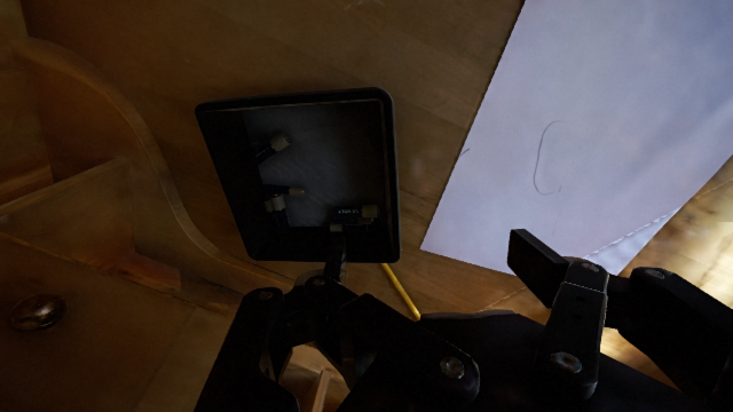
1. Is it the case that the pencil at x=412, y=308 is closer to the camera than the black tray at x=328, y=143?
no
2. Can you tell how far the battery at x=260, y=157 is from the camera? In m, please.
about 0.300 m
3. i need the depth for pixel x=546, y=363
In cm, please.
about 6.6 cm
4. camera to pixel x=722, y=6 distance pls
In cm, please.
about 20.6 cm
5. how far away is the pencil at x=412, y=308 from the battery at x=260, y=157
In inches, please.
about 10.6 in
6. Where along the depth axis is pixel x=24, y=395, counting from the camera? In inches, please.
about 5.7 in
